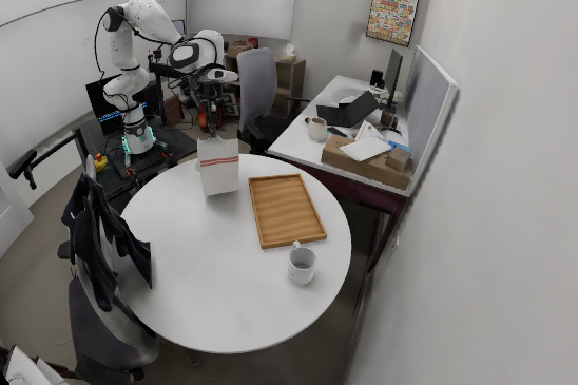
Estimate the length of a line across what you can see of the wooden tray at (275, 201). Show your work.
Real size ≈ 20.7 cm
Opposite edges: (257, 213), (309, 203)
Size in pixels = √((309 - 257)² + (213 - 203)²) = 53 px
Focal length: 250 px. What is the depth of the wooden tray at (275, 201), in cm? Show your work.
Depth = focal length × real size / size in pixels = 250 × 20.7 / 53 = 97.6 cm
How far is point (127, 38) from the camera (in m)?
0.725
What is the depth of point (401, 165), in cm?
107.6
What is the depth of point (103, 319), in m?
0.430
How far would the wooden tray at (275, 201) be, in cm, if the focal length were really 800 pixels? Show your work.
Depth = focal length × real size / size in pixels = 800 × 20.7 / 53 = 312.5 cm
